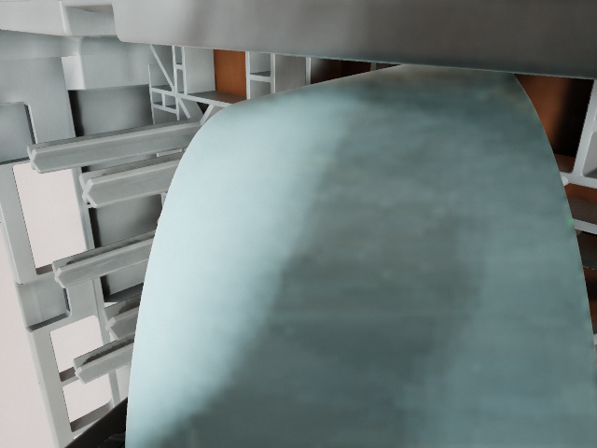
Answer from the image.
(1) What's the range from the camera to pixel (440, 27)?
[1] 3.0 centimetres [2] 5.4 centimetres
Solution: [2] 5.4 centimetres
(2) quick check: pixel (374, 177) or pixel (71, 2) closer to cam?
[1] pixel (374, 177) [2] pixel (71, 2)
Solution: [1] pixel (374, 177)
(3) How far from the camera would you say pixel (137, 424) is?
[1] 2.9 centimetres [2] 5.5 centimetres [3] 10.3 centimetres [4] 1.6 centimetres
Solution: [2] 5.5 centimetres
(4) whats closer to the camera pixel (6, 98) or pixel (227, 413)
[1] pixel (227, 413) [2] pixel (6, 98)
Solution: [1] pixel (227, 413)
(5) Estimate how far from the lens pixel (572, 326) is.
[1] 4.5 centimetres [2] 19.1 centimetres [3] 9.2 centimetres [4] 2.2 centimetres
Solution: [1] 4.5 centimetres
(6) How distant is pixel (440, 27) from pixel (227, 413)?
[1] 2.1 centimetres [2] 1.0 centimetres [3] 4.6 centimetres [4] 0.4 centimetres
Solution: [3] 4.6 centimetres
(7) What's the straight distance from pixel (137, 424) over to pixel (71, 2)?
[1] 15.5 centimetres [2] 10.7 centimetres [3] 32.2 centimetres [4] 22.3 centimetres
Solution: [2] 10.7 centimetres
